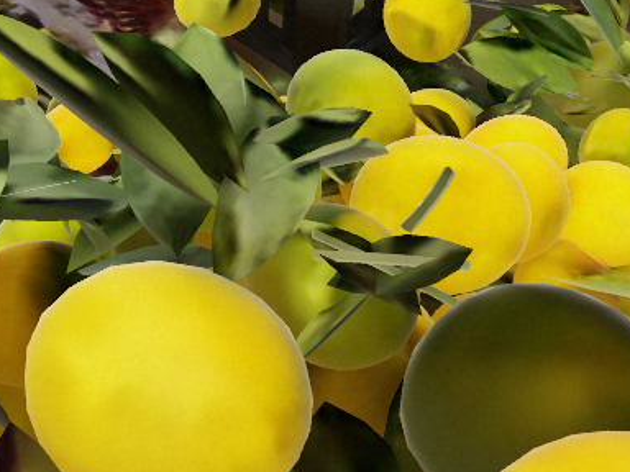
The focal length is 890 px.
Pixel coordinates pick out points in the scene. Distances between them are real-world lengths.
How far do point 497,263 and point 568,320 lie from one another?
0.137 m

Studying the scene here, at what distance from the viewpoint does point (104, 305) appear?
17.1 cm

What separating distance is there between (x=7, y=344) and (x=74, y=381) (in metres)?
0.152

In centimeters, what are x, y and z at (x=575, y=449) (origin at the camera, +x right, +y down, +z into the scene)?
(4.4, 3.6, 14.8)

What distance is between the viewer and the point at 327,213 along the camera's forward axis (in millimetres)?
238

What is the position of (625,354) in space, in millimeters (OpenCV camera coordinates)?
(61, 23, 174)

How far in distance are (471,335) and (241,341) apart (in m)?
0.048

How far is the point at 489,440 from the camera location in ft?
0.576

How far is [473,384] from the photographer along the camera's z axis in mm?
178

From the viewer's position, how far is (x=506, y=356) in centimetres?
17.7

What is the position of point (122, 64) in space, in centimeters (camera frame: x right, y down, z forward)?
(-4.3, -3.8, 20.1)

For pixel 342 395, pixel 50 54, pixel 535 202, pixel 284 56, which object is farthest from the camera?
pixel 284 56

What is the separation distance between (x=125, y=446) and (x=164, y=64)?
83 millimetres

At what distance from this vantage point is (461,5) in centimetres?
57.7

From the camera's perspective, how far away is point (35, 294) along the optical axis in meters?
0.301

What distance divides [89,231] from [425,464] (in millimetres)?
128

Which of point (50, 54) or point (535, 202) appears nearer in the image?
point (50, 54)

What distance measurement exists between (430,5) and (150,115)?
0.401 m

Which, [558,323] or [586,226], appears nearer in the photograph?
[558,323]

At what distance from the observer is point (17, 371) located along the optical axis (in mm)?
311

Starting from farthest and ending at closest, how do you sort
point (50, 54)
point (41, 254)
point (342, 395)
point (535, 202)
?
point (535, 202) → point (41, 254) → point (342, 395) → point (50, 54)

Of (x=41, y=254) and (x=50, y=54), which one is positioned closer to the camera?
(x=50, y=54)

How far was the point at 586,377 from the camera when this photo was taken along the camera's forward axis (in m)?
0.171
